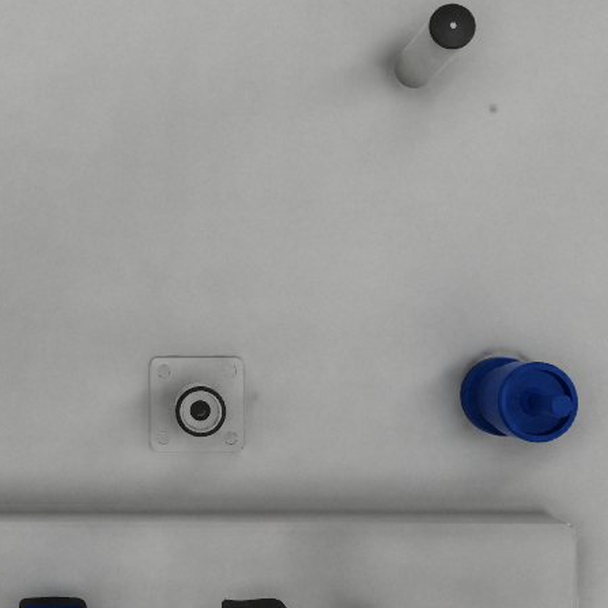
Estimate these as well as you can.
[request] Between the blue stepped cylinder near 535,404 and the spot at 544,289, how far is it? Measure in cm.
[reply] 2.9 cm
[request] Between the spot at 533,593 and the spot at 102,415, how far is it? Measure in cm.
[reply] 8.2 cm
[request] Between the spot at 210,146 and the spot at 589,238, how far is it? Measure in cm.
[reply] 7.4 cm
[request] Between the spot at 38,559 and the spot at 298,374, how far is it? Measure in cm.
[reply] 5.8 cm
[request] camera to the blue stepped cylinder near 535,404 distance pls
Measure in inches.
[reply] 5.2 in
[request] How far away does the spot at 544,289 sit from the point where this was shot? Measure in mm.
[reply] 153 mm
